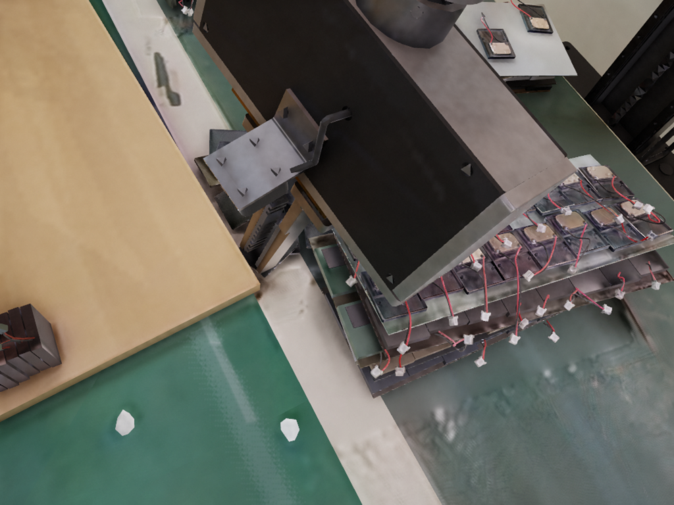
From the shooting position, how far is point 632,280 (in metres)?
0.325

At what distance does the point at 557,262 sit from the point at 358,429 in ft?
0.477

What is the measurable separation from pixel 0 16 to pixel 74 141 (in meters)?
0.126

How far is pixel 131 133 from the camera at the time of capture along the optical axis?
0.355 meters

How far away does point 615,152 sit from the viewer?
44.3 centimetres

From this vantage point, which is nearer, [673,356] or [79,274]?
[79,274]

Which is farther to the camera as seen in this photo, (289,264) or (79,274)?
(289,264)

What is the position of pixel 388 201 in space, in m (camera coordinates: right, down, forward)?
(0.019, -0.019, 0.198)

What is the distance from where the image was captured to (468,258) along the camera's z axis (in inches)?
11.40

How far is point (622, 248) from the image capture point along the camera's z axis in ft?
1.017

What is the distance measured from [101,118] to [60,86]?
3.9cm

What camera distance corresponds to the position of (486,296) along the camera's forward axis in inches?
10.69

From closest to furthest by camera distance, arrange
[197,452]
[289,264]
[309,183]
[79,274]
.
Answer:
[309,183] → [197,452] → [79,274] → [289,264]

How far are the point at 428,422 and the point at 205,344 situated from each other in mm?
137

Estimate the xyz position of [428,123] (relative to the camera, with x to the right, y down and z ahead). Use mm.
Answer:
(29, -41, 170)

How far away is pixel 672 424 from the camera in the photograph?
336 millimetres

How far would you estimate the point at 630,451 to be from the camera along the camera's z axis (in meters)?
0.323

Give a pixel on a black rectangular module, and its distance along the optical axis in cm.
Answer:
[575,232], 31.2 cm
